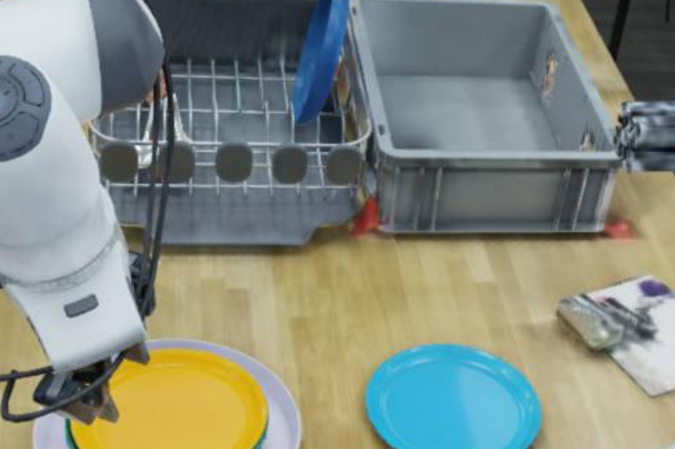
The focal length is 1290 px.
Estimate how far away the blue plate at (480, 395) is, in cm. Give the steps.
Physical size ~ 17.7 cm
Opposite edges: (366, 407), (540, 407)
Size in pixels = 540 - 366 = 174 px
Depth = focal length * physical size / size in pixels = 1290 * 17.7 / 174 = 131.2 cm
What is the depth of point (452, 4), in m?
1.768
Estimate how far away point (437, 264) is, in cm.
149.3
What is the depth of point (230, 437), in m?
1.190
